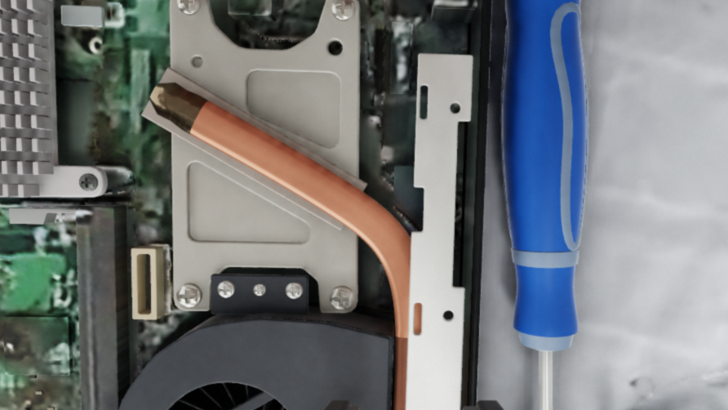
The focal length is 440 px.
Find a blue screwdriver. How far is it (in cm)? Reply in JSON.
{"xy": [559, 189], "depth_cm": 10.6}
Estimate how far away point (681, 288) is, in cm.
13.2
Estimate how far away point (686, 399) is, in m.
0.14
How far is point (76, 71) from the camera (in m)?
0.11
